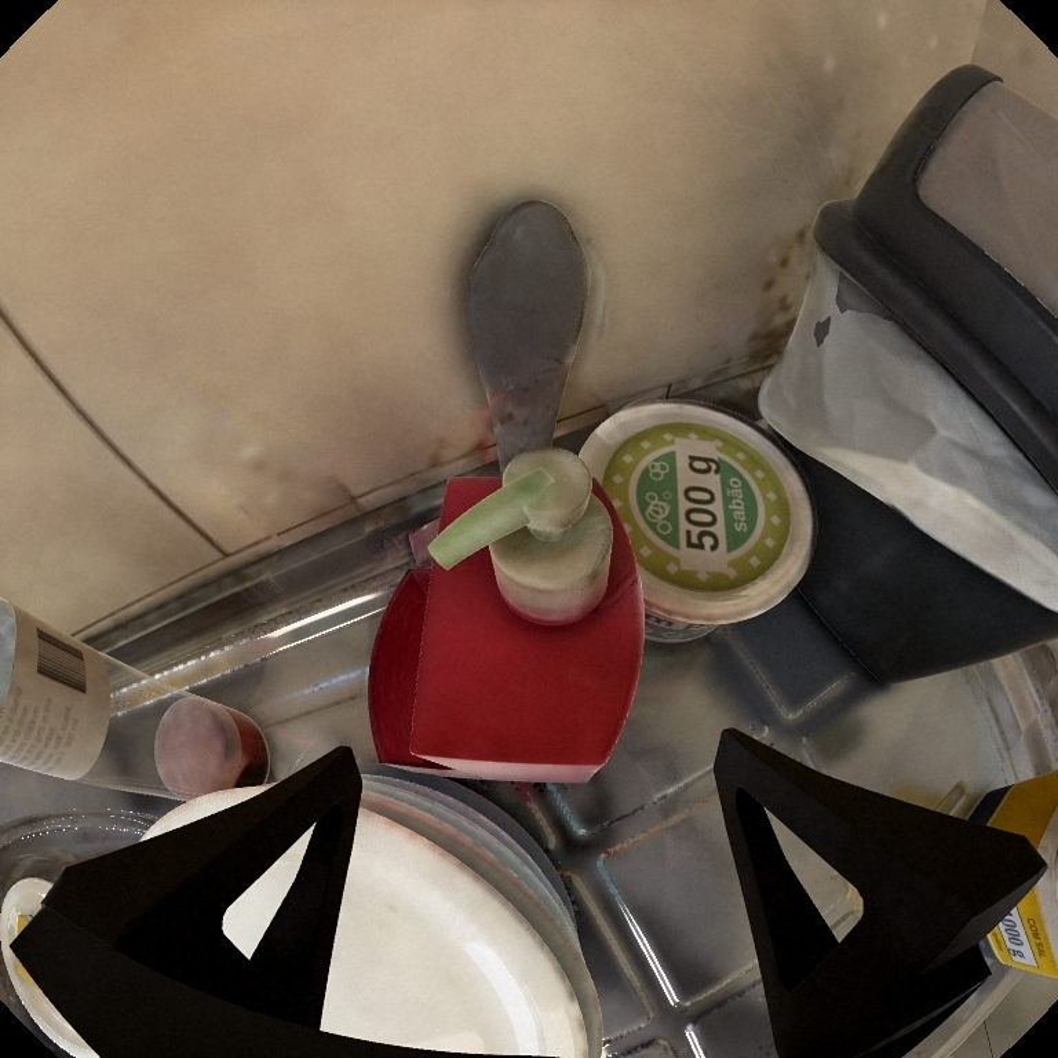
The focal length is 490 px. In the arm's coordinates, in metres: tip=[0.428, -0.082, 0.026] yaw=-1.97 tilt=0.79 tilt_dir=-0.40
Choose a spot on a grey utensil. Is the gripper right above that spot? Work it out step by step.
Grey utensil: at (548, 272)
Going straight down, the gripper lands at: (536, 768)
Gap right in the image ≈ 0.012 m
Gap up in the image ≈ 0.177 m
Image right, in the arm's axes = (cos(yaw), sin(yaw)) = (cos(-1.97), sin(-1.97)) = (-0.389, -0.921)
Image up, in the arm's axes = (-sin(yaw), cos(yaw)) = (0.921, -0.389)
Move = gap right × image right + gap up × image up = 0.012 × (-0.389, -0.921) + 0.177 × (0.921, -0.389) = (0.158, -0.080) m
New position = tip + move = (0.428, -0.082) + (0.158, -0.080) = (0.586, -0.162) m
Distance to move = √(0.158² + (-0.080)²) = 0.177 m
Lined up (within 0.02 m)? 0.177 ≥ 0.02, so no
